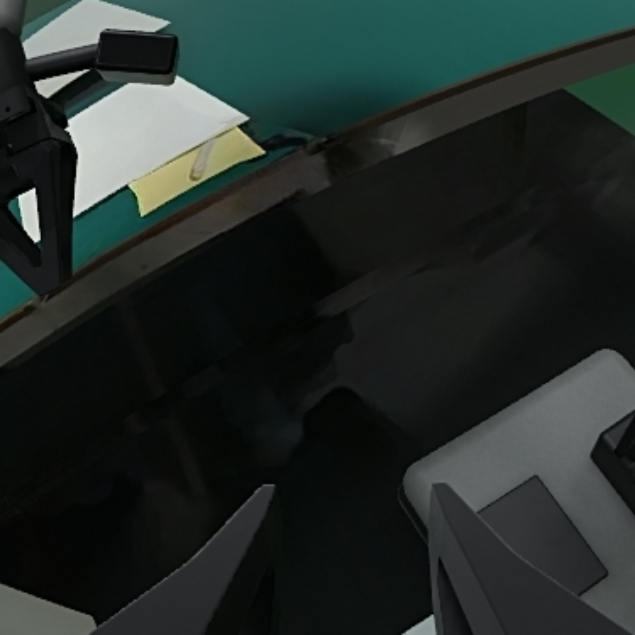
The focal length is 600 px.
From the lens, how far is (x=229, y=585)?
0.070 m

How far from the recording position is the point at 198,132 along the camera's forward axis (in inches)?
24.50

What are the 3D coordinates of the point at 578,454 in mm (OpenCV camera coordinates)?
(420, 214, 877)

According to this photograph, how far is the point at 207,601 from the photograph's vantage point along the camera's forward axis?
6.5cm

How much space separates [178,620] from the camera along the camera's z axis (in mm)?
61

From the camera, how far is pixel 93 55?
28.8 centimetres

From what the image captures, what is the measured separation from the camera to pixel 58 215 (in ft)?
0.957

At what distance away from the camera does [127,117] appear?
2.240 feet

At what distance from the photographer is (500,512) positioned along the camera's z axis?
843 mm

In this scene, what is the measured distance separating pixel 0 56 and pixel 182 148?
0.350 meters

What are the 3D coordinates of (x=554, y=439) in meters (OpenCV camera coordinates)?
(0.385, 0.193, 0.901)

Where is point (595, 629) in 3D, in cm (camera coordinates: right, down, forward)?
(3.0, 3.3, 5.4)

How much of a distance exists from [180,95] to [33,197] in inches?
8.27

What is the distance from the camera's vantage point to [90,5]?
37.81 inches
